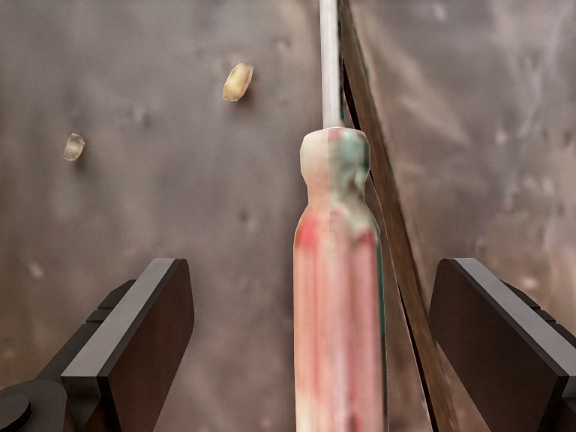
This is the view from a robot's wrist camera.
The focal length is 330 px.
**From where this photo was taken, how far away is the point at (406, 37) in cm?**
The depth is 10.4 centimetres.

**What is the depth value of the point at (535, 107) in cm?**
The camera is 10.3 centimetres from the point at (535, 107).

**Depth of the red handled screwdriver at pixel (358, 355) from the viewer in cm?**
7.5 centimetres or so.

